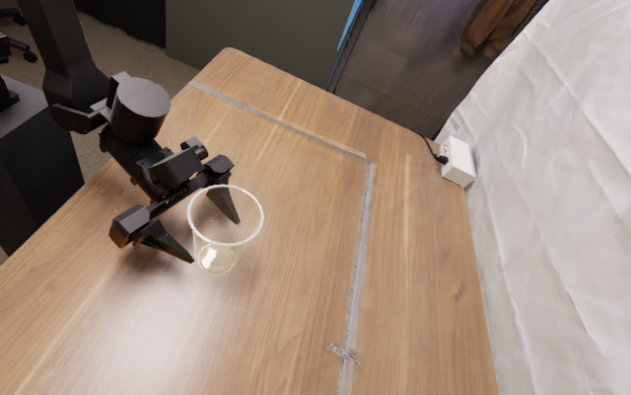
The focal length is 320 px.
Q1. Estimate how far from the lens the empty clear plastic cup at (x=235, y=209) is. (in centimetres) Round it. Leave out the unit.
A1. 47

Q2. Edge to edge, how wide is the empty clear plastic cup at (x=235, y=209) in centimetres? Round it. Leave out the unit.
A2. 9

